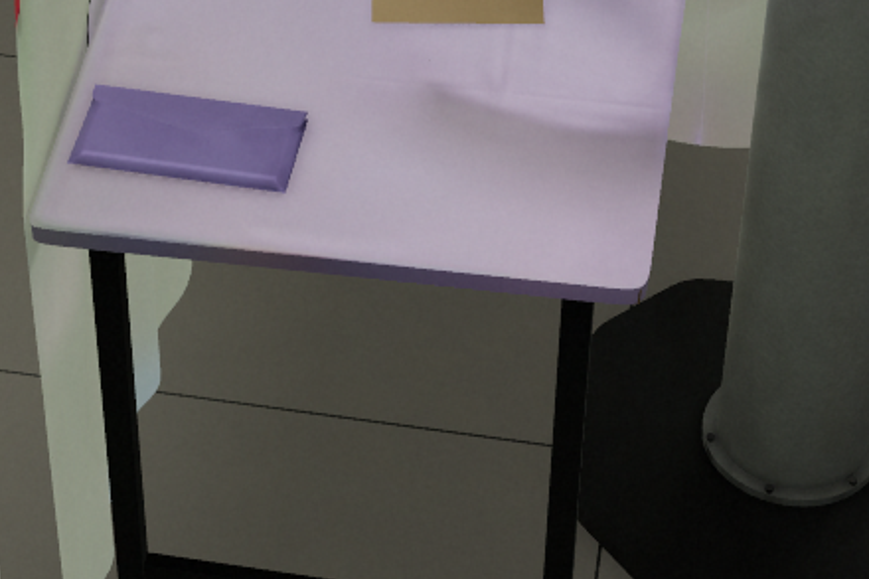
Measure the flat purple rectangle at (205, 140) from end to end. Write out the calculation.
Physical size ≈ 21.8 cm
Opposite edges: (83, 124), (297, 152)
Size in pixels = sqrt((297 - 83)^2 + (152 - 124)^2) = 216 px
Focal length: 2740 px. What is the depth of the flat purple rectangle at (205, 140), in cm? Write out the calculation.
Depth = focal length * physical size / size in pixels = 2740 * 21.8 / 216 = 276.5 cm
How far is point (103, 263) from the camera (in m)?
2.744
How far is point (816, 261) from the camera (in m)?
3.005
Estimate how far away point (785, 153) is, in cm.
293.8
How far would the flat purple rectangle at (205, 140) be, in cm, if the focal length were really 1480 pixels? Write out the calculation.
Depth = focal length * physical size / size in pixels = 1480 * 21.8 / 216 = 149.4 cm
